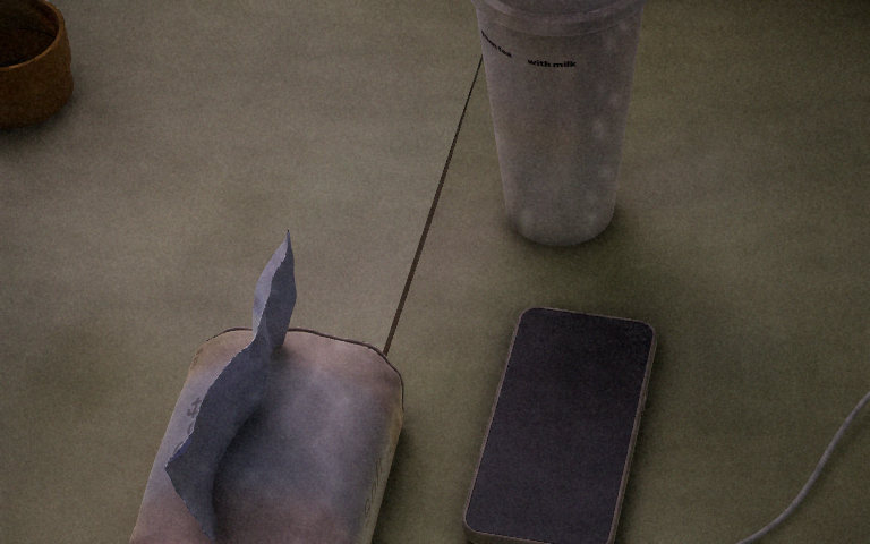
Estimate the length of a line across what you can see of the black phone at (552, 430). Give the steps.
Actual span ≈ 7.2 cm
Edge pixels: (490, 416), (634, 449)
Apparent span = √((634 − 490)² + (449 − 416)²) = 148 px
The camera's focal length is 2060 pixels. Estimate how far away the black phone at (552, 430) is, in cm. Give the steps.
Distance = focal length × actual span ÷ apparent span = 2060 × 7.2 ÷ 148 = 100.2 cm
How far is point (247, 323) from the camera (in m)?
1.07
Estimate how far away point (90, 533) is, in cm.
98.1
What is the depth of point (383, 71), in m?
1.21
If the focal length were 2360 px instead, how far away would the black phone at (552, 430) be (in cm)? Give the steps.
Distance = focal length × actual span ÷ apparent span = 2360 × 7.2 ÷ 148 = 114.8 cm
